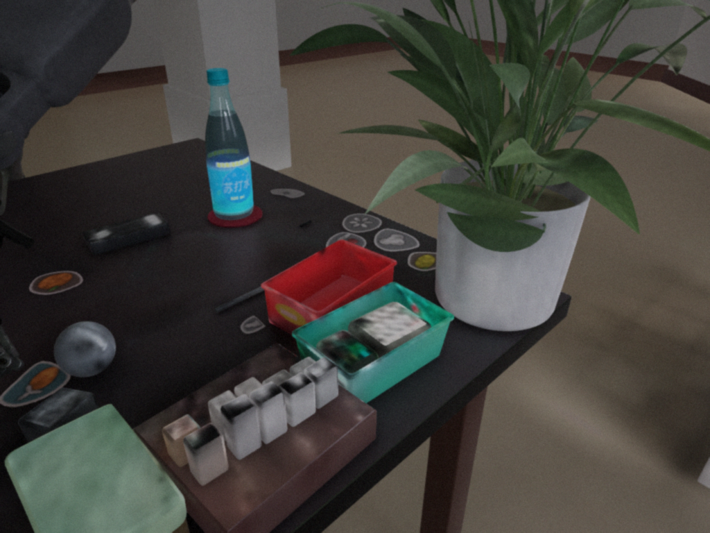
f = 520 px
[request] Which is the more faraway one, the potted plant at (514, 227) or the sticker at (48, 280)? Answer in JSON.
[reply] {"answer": "sticker"}
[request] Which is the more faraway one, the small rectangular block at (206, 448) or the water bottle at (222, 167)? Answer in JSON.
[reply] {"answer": "water bottle"}
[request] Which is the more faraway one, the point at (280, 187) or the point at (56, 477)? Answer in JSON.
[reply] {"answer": "point at (280, 187)"}
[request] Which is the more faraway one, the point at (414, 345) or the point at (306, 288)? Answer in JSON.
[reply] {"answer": "point at (306, 288)"}
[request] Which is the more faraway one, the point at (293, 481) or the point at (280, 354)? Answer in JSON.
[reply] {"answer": "point at (280, 354)"}
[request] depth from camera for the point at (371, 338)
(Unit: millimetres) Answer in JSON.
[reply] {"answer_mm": 523}
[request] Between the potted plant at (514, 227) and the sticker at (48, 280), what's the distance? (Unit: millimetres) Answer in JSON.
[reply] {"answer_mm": 598}
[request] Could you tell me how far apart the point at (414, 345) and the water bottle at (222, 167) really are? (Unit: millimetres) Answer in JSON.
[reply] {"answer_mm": 446}
